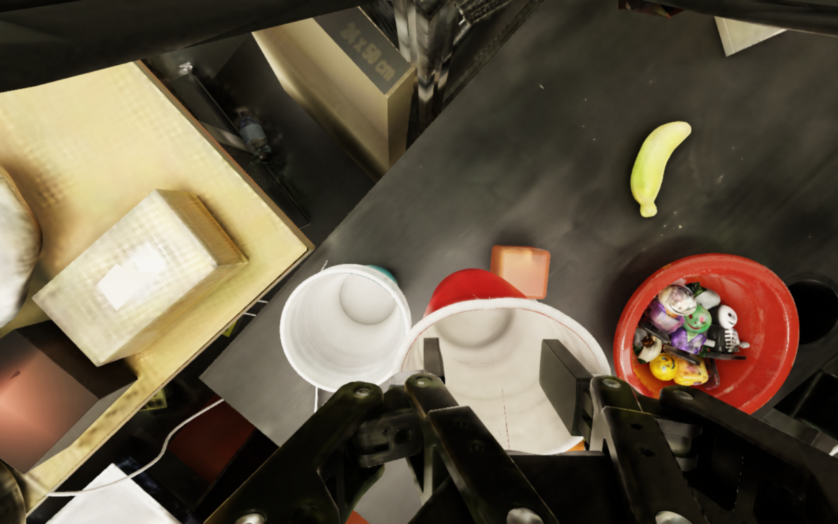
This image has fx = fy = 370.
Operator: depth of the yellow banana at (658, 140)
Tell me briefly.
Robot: It's 36.0 cm away.
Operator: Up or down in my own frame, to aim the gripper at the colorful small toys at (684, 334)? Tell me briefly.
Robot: Move the gripper down.
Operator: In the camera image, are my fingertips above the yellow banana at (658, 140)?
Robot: No.
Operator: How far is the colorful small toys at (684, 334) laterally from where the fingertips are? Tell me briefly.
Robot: Probably 23.6 cm to the right.
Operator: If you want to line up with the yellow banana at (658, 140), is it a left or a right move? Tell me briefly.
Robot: Hmm, right.
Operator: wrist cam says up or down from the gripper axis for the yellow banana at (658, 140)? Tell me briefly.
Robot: Nudge it up.
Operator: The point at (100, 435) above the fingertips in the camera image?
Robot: No.
